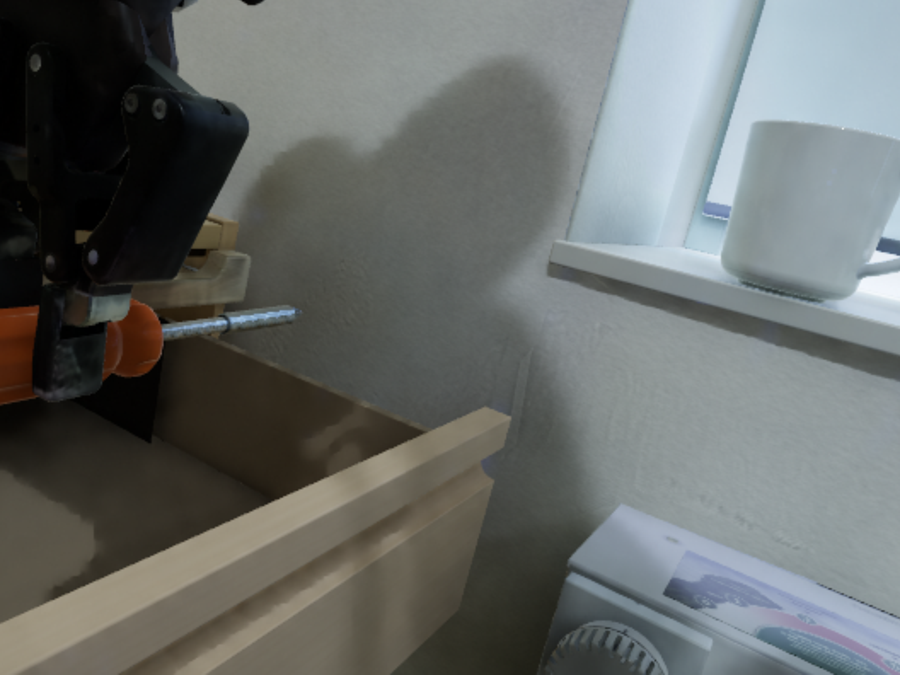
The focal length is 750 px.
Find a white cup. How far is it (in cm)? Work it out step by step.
Pixel: (788, 196)
Endpoints: (837, 301), (875, 132)
Size in pixels = √((875 - 837)² + (301 - 132)²) = 173 px
True size ≈ 9.9 cm
Distance = focal length · true size / size in pixels = 750 · 9.9 / 173 = 42.9 cm
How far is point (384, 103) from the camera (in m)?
0.615
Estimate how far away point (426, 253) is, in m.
0.602
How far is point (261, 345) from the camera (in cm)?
70.0
